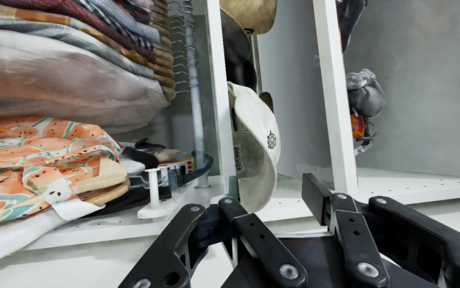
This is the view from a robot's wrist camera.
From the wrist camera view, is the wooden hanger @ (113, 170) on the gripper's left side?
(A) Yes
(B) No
(A)
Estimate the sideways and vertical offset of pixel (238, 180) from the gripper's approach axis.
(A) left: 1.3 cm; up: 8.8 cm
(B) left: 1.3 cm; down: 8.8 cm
(B)
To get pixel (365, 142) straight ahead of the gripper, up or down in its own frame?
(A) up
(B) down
(B)
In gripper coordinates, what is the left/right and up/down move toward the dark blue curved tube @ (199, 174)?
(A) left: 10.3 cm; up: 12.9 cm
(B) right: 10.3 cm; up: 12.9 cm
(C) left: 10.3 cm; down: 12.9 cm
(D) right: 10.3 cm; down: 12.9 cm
(C)
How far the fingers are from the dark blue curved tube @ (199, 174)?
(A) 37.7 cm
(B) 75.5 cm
(A)
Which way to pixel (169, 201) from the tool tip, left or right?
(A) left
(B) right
(A)
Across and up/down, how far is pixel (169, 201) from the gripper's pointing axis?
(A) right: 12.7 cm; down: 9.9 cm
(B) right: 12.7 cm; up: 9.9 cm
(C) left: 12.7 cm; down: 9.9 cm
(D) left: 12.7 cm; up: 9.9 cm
(C)
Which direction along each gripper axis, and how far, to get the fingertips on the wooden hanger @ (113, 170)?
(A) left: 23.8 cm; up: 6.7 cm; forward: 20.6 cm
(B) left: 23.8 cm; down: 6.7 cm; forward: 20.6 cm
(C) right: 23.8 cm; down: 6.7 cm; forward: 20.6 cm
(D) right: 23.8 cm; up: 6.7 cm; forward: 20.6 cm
(B)
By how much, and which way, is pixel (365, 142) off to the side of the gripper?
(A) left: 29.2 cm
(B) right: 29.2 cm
(B)
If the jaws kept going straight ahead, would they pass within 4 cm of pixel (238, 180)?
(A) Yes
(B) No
(B)
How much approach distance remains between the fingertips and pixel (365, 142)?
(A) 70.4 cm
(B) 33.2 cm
(B)
